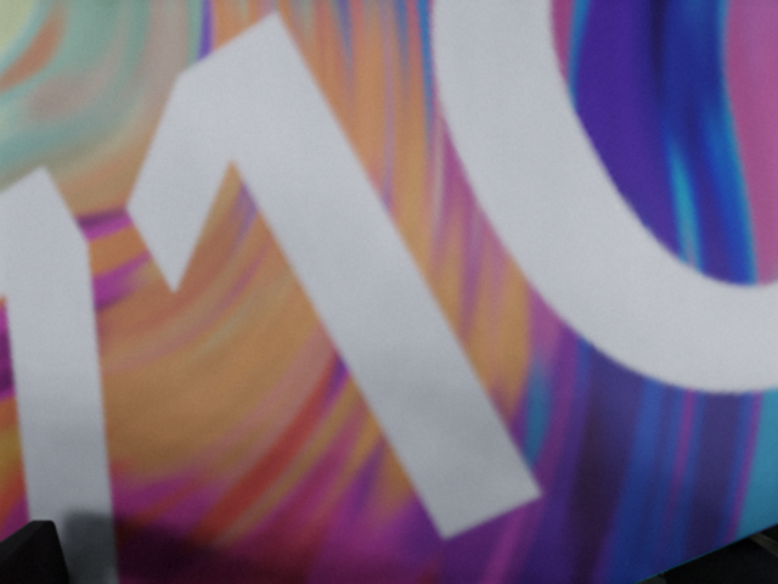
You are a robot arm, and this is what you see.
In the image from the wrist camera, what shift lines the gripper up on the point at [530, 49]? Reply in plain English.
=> About 20 mm right and 69 mm up.
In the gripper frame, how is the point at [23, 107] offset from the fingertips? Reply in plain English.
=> You'd move 48 mm left, 60 mm up and 24 mm forward.
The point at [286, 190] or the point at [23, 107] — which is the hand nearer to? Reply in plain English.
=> Should be the point at [286, 190].
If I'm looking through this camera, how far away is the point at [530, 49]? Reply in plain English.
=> Approximately 87 mm.
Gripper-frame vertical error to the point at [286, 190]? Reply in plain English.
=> Move 51 mm up.
